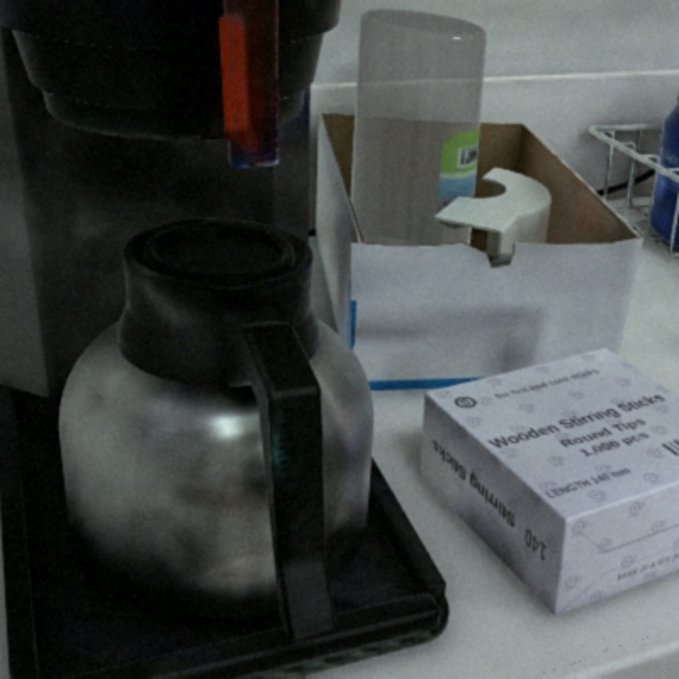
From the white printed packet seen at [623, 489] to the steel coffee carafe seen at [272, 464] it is 20.9 cm.
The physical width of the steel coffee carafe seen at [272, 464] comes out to 15.3 cm.
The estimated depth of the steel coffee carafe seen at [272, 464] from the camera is 39.9 cm.
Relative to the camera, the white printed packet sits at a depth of 51.5 cm.
